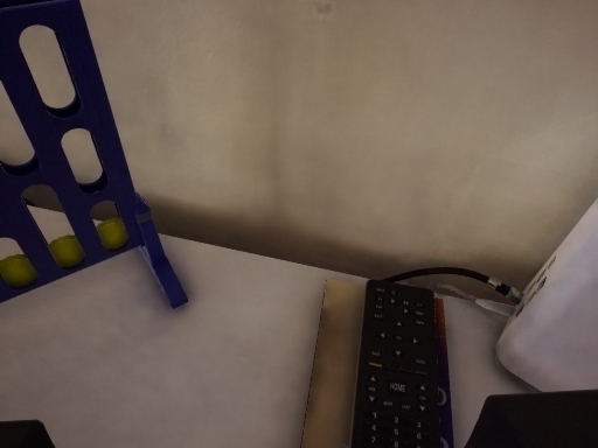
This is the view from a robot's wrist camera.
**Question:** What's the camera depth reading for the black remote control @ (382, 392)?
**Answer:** 0.29 metres.

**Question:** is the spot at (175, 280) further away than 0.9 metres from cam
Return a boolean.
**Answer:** False

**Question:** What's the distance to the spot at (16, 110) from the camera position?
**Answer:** 0.24 metres.

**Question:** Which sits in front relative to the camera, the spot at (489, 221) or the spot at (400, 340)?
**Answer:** The spot at (400, 340).

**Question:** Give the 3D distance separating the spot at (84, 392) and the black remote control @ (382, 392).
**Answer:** 0.22 metres.

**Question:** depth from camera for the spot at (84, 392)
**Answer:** 0.32 metres.

